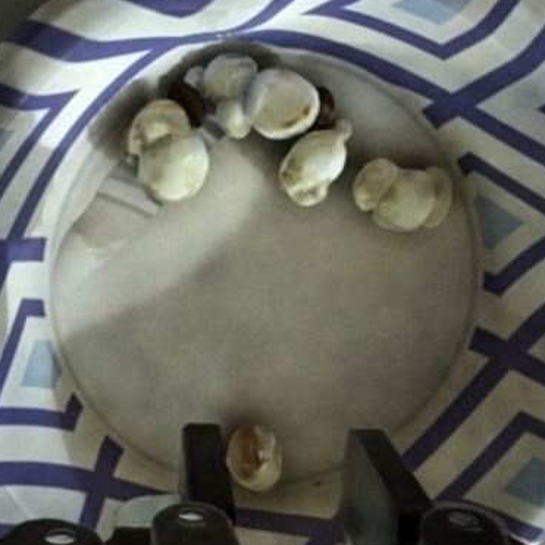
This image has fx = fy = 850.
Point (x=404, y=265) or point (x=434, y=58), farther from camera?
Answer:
point (x=404, y=265)
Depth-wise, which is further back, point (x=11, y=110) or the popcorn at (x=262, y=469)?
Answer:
the popcorn at (x=262, y=469)
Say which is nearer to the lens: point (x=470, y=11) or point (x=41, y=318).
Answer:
point (x=470, y=11)
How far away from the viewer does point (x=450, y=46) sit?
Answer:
170 mm
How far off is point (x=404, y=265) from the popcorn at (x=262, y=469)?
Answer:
58 mm
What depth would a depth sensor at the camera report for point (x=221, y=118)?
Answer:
182 mm
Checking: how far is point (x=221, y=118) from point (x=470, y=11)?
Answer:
53 mm
